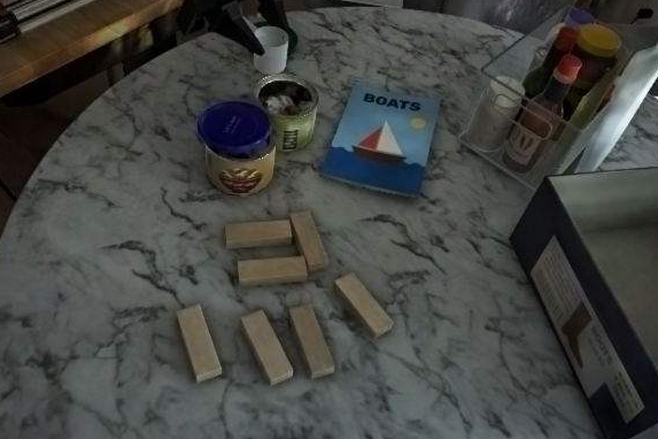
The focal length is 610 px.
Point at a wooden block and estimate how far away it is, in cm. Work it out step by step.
Pixel: (366, 317)
Opposite edges: (341, 278), (384, 332)
Size in pixels = √((384 - 341)² + (332 - 278)²) = 69 px
True size ≈ 7.6 cm
Depth = focal length × true size / size in pixels = 610 × 7.6 / 69 = 67.2 cm
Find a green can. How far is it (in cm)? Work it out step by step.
Pixel: (295, 131)
Opposite edges: (273, 74), (307, 144)
Size in pixels = √((307 - 273)² + (144 - 74)²) = 78 px
True size ≈ 10.3 cm
Depth = focal length × true size / size in pixels = 610 × 10.3 / 78 = 80.6 cm
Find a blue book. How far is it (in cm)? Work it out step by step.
Pixel: (400, 144)
Opposite edges: (337, 129), (429, 149)
Size in pixels = √((429 - 337)² + (149 - 129)²) = 94 px
True size ≈ 12.8 cm
Depth = focal length × true size / size in pixels = 610 × 12.8 / 94 = 83.1 cm
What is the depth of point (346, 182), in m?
0.783
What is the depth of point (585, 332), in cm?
62.9
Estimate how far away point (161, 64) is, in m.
0.880
